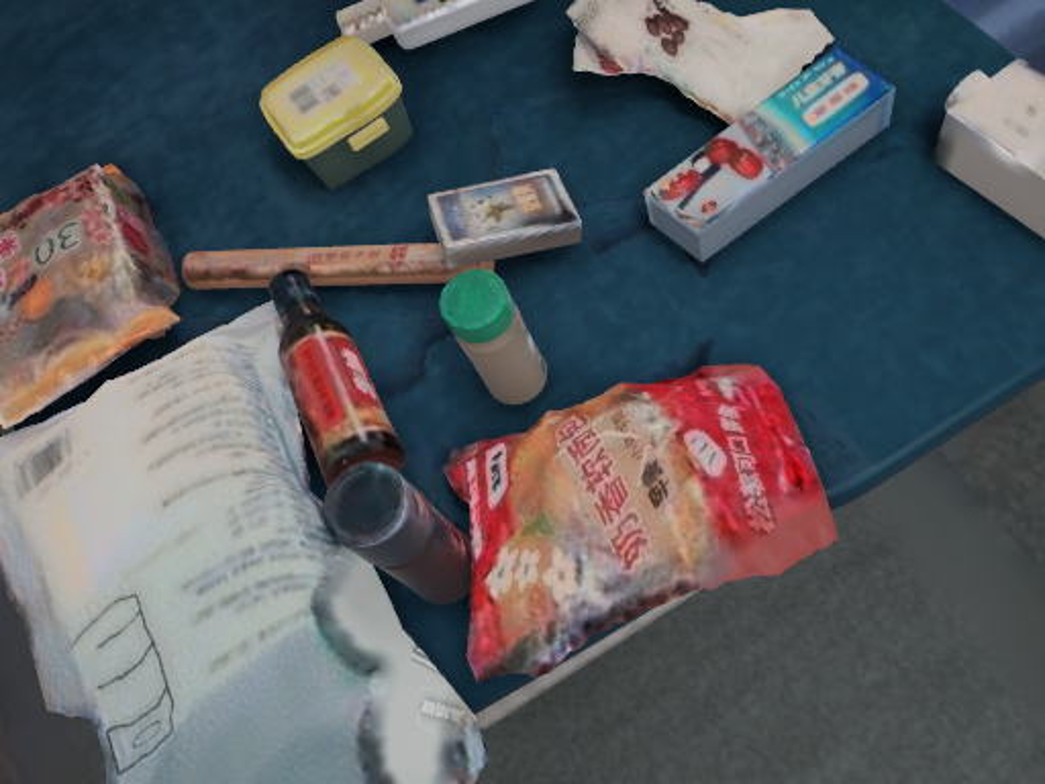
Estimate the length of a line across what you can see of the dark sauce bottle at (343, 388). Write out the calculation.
True size ~ 4.9 cm
Edge pixels: (296, 407), (371, 378)
Size in pixels = sqrt((371 - 296)**2 + (407 - 378)**2) = 80 px
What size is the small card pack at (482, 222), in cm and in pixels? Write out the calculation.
True size ~ 9.1 cm
Edge pixels: (435, 232), (572, 204)
Size in pixels = sqrt((572 - 435)**2 + (232 - 204)**2) = 140 px
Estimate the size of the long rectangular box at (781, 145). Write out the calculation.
True size ~ 16.2 cm
Edge pixels: (665, 233), (877, 74)
Size in pixels = sqrt((877 - 665)**2 + (233 - 74)**2) = 265 px
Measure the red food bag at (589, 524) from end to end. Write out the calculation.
True size ~ 19.8 cm
Edge pixels: (471, 573), (801, 438)
Size in pixels = sqrt((801 - 471)**2 + (573 - 438)**2) = 357 px
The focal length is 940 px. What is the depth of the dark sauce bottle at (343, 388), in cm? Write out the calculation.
Distance = focal length * true size / size in pixels = 940 * 4.9 / 80 = 57.6 cm
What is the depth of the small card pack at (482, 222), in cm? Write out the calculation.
Distance = focal length * true size / size in pixels = 940 * 9.1 / 140 = 61.1 cm
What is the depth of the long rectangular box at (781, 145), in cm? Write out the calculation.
Distance = focal length * true size / size in pixels = 940 * 16.2 / 265 = 57.5 cm
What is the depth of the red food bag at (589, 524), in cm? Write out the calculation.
Distance = focal length * true size / size in pixels = 940 * 19.8 / 357 = 52.1 cm
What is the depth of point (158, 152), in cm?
76.5
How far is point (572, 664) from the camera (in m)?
1.218
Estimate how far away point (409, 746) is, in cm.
49.6
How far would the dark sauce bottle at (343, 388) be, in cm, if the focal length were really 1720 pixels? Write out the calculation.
Distance = focal length * true size / size in pixels = 1720 * 4.9 / 80 = 105.3 cm
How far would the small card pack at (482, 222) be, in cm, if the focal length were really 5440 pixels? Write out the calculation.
Distance = focal length * true size / size in pixels = 5440 * 9.1 / 140 = 353.6 cm
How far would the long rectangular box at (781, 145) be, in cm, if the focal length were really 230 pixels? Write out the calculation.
Distance = focal length * true size / size in pixels = 230 * 16.2 / 265 = 14.1 cm
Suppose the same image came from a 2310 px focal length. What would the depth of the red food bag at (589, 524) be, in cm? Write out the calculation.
Distance = focal length * true size / size in pixels = 2310 * 19.8 / 357 = 128.1 cm
